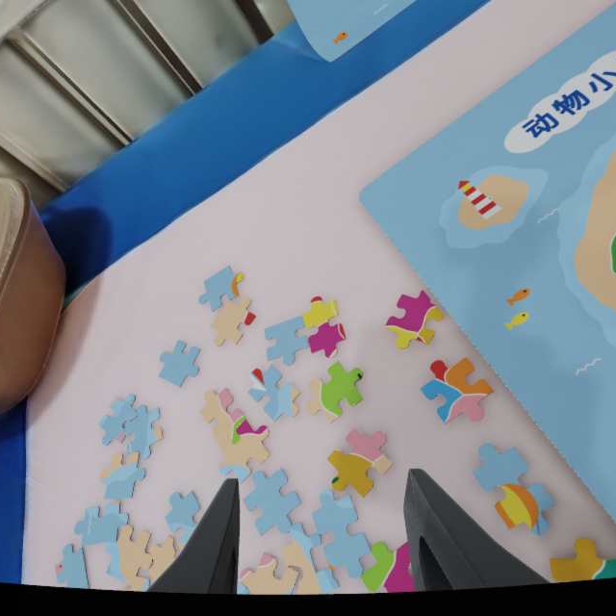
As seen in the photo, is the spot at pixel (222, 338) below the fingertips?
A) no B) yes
A
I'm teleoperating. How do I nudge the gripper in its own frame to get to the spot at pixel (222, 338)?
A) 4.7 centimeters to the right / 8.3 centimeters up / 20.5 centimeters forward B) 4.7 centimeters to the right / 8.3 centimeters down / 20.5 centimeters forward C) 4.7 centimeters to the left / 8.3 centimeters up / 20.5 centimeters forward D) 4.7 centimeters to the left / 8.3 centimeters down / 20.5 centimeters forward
D
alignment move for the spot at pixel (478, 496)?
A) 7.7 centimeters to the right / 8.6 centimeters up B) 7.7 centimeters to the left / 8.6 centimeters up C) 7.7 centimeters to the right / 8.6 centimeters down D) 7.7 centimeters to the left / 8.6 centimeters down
C
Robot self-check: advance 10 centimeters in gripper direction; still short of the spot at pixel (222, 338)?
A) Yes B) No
A
